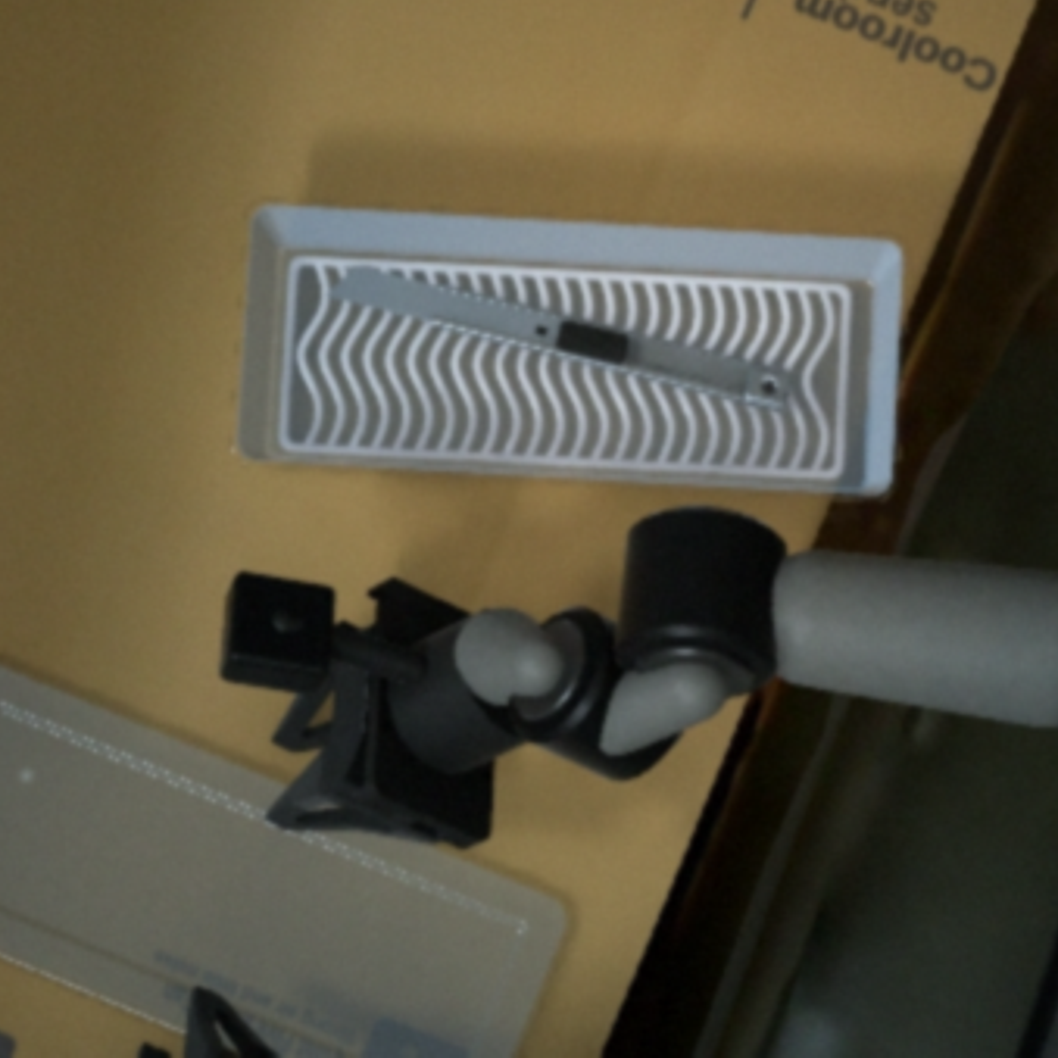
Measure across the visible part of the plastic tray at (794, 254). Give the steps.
Actual span ≈ 28.8 cm
Opposite edges: (237, 331), (904, 369)
Span in the image = √((904 − 237)² + (369 − 331)²) = 668 px
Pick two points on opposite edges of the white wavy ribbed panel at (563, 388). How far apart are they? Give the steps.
Actual span ≈ 8.8 cm
Opposite edges: (560, 467), (570, 268)
Span in the image = √((570 − 560)² + (467 − 268)²) = 199 px
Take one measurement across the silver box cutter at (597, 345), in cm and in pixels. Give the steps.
Actual span ≈ 20.2 cm
Opposite edges: (340, 281), (788, 393)
Span in the image = √((788 − 340)² + (393 − 281)²) = 462 px
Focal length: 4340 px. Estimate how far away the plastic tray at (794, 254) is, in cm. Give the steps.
Distance = focal length × actual span ÷ span in the image = 4340 × 28.8 ÷ 668 = 187.1 cm
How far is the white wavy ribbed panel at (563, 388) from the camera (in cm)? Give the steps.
Distance = focal length × actual span ÷ span in the image = 4340 × 8.8 ÷ 199 = 191.9 cm
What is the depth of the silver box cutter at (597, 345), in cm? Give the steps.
Distance = focal length × actual span ÷ span in the image = 4340 × 20.2 ÷ 462 = 189.8 cm
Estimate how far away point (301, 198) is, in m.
1.917
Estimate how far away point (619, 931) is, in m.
1.886
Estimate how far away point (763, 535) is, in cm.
168.8
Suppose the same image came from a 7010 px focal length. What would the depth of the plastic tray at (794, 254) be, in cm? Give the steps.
Distance = focal length × actual span ÷ span in the image = 7010 × 28.8 ÷ 668 = 302.2 cm
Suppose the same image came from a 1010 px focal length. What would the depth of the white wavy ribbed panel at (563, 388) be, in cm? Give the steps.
Distance = focal length × actual span ÷ span in the image = 1010 × 8.8 ÷ 199 = 44.7 cm
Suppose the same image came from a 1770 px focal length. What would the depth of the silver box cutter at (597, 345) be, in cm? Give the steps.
Distance = focal length × actual span ÷ span in the image = 1770 × 20.2 ÷ 462 = 77.4 cm
